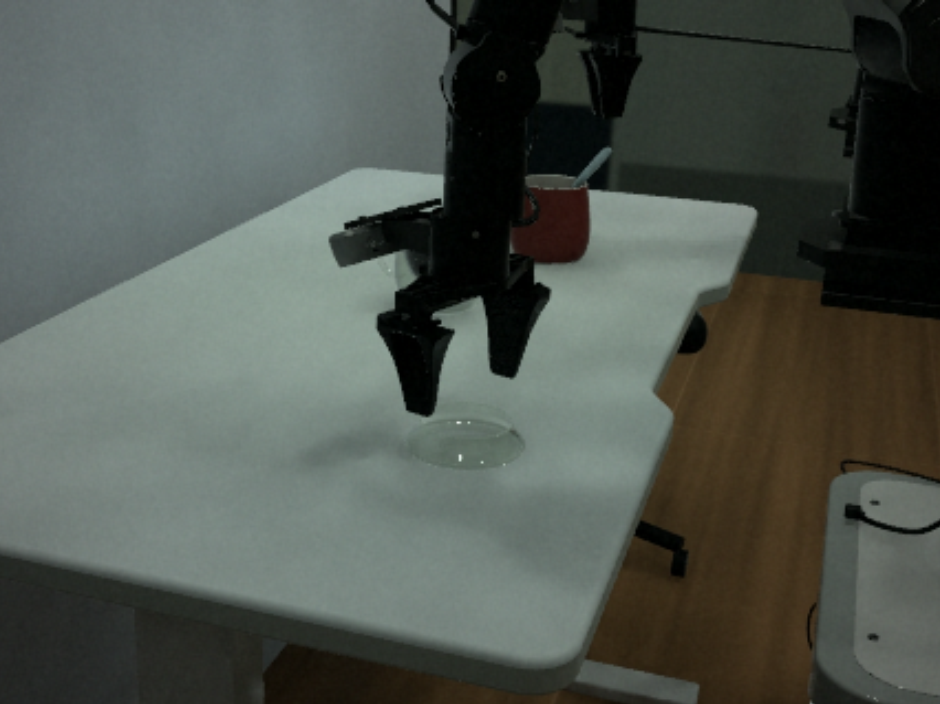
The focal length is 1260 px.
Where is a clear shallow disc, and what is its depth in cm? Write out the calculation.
Position in the image: (482, 442)
Edge pixels: (406, 435), (520, 435)
Size in the image = 520 - 406 = 114 px
True size ≈ 8.5 cm
Depth = focal length * true size / size in the image = 1260 * 8.5 / 114 = 93.9 cm
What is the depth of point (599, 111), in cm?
143.8
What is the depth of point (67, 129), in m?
1.273
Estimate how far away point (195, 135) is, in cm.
152.4
